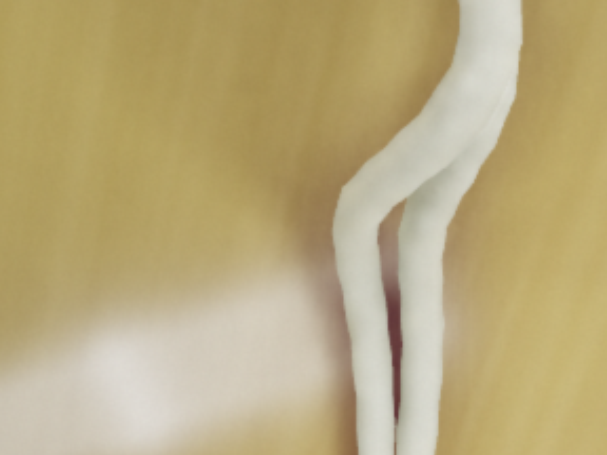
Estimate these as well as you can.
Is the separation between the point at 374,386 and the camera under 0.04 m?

No.

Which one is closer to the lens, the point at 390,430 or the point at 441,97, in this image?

The point at 441,97.

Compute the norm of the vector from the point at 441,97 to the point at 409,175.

0.007 m.

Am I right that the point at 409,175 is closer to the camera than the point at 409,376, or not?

Yes.

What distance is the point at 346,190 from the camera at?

0.077 m.

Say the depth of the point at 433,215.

0.079 m.

